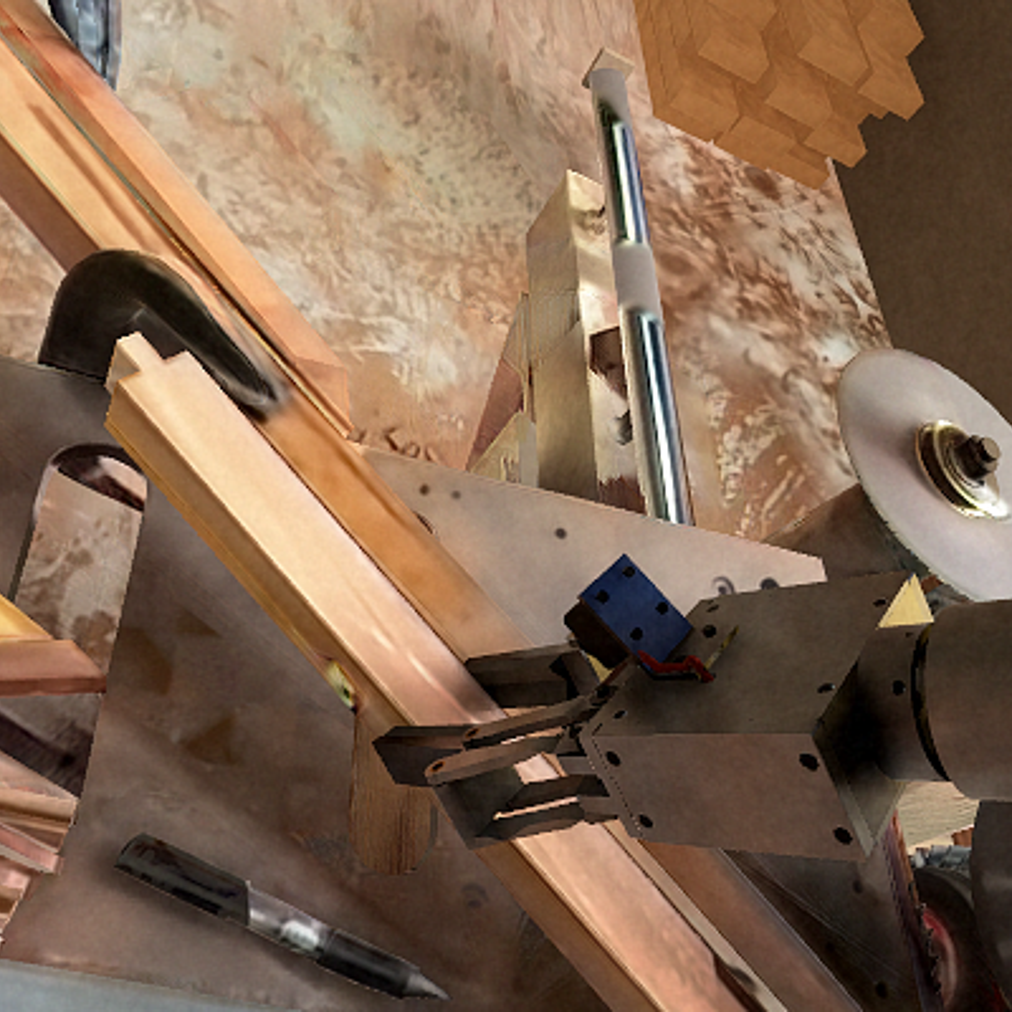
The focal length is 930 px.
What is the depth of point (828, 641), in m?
0.265
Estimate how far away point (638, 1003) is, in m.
0.381
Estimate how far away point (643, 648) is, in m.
0.294
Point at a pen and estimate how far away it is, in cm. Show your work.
Location: (198, 874)
Edge pixels: (124, 847), (446, 1001)
Span in pixels = √((446 − 124)² + (1001 − 847)²) = 357 px
Actual span ≈ 14.2 cm
Distance from the camera = focal length × actual span / span in pixels = 930 × 14.2 / 357 = 37.0 cm
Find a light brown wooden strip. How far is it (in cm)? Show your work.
Location: (325, 610)
Edge pixels: (245, 588), (331, 513)
Span in pixels = √((331 − 245)² + (588 − 513)²) = 114 px
Actual span ≈ 4.7 cm
Distance from the camera = focal length × actual span / span in pixels = 930 × 4.7 / 114 = 38.3 cm
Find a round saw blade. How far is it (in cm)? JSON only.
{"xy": [957, 466], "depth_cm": 74.7}
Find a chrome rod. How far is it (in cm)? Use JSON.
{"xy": [654, 390], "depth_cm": 79.3}
